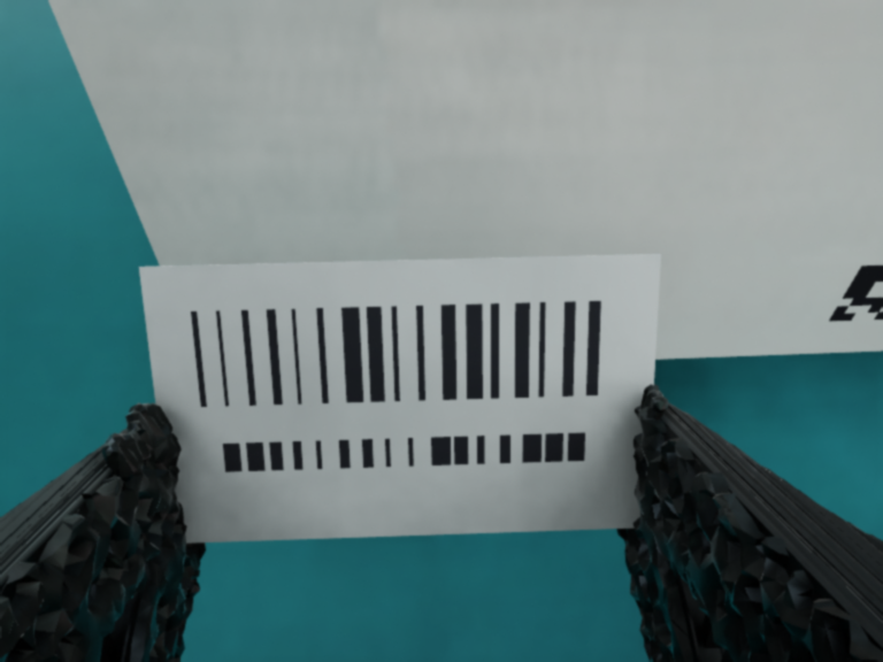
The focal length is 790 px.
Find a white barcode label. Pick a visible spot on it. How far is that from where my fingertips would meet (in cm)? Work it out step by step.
Where the fingertips would meet: at (409, 438), depth: about 9.9 cm
White barcode label: at (427, 395), depth: about 8.8 cm
Ahead = object depth - fingertip depth = 8.8 - 9.9 = -1.1 cm
Right of the fingertips: about 0.2 cm
Down from the fingertips: about -0.6 cm
Straight-line distance = sqrt(ahead^2 + right^2 + down^2) = sqrt((-1.1)^2 + 0.2^2 + (-0.6)^2) = 1.3 cm
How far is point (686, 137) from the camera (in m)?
0.13
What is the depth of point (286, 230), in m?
0.14
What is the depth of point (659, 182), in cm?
13.8
